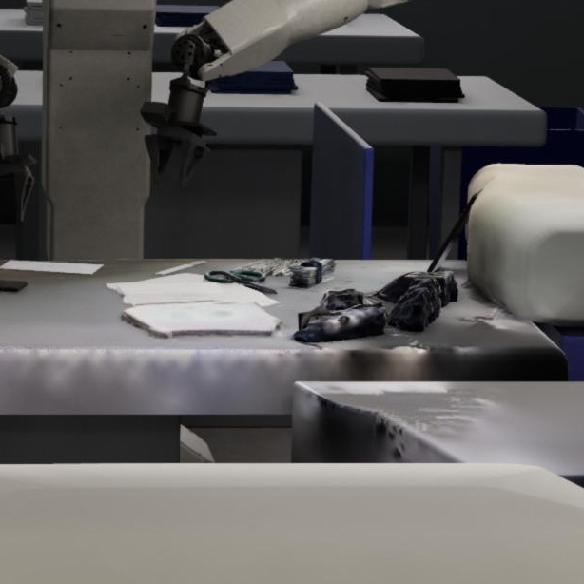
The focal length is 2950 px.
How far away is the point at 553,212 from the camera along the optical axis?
14.891 ft

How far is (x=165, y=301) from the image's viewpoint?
4580mm

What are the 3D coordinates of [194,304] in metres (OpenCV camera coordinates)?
(-0.150, 0.020, 4.523)

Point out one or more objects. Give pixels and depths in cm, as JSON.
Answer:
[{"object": "beige rounded block", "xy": [554, 214], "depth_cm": 452.3}, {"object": "upright rectangular panel", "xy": [343, 214], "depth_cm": 601.8}, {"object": "green handled scissors", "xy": [249, 282], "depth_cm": 473.8}]

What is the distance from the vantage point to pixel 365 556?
3.01 m

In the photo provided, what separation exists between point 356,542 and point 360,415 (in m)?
1.07

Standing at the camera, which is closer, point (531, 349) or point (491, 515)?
point (491, 515)

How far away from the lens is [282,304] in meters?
4.60

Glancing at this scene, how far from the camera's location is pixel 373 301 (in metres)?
4.65

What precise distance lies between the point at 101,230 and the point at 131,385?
1010 mm

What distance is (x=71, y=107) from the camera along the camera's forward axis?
517.1 centimetres

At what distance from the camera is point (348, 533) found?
3.04m

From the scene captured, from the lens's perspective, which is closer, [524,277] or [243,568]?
[243,568]

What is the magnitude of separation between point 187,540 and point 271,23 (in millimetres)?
2008

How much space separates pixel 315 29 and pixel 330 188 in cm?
127.3

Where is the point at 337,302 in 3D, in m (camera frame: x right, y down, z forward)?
(0.068, 0.017, 4.453)

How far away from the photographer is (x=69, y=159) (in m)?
5.19

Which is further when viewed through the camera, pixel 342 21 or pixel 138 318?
pixel 342 21
